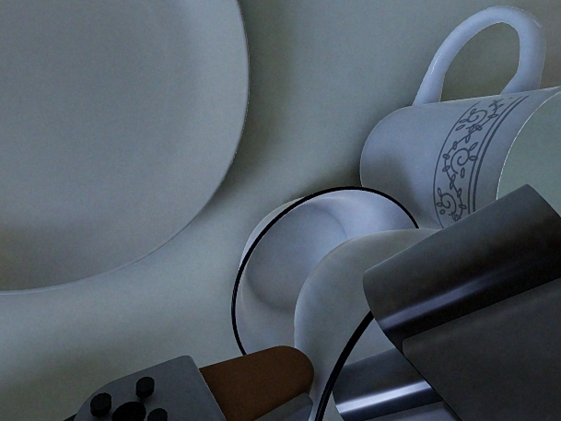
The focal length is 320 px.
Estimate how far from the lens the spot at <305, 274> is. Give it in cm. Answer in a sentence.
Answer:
Along the camera's viewing axis, the spot at <305, 274> is 21.6 centimeters out.
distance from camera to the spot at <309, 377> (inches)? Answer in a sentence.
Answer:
From where the picture was taken, the spot at <309, 377> is about 3.5 inches away.
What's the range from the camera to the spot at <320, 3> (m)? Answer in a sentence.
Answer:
The distance from the camera to the spot at <320, 3> is 0.186 meters.
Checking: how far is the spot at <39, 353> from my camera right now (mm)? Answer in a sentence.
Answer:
The distance from the camera to the spot at <39, 353> is 175 millimeters.
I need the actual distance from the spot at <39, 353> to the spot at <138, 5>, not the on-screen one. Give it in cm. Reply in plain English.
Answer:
Straight-line distance, the spot at <39, 353> to the spot at <138, 5>: 18.6 centimeters.
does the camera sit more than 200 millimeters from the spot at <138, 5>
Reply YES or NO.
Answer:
NO
